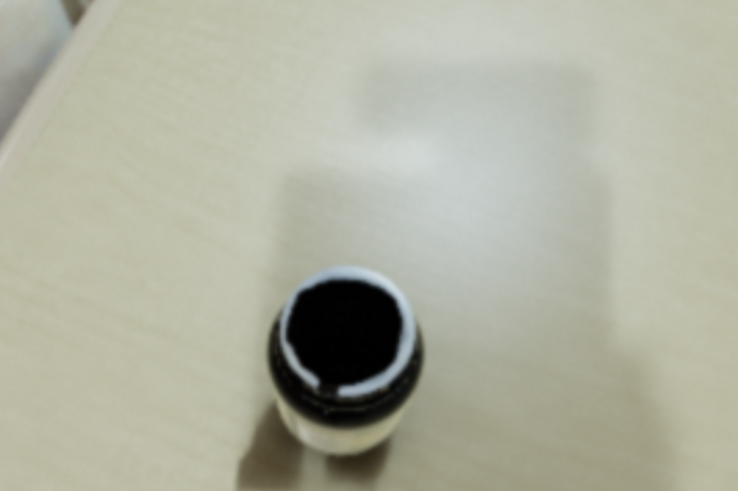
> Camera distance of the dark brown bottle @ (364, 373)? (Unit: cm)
27.6 centimeters or so.
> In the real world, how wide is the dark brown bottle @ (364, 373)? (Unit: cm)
Around 4.5 centimeters across.
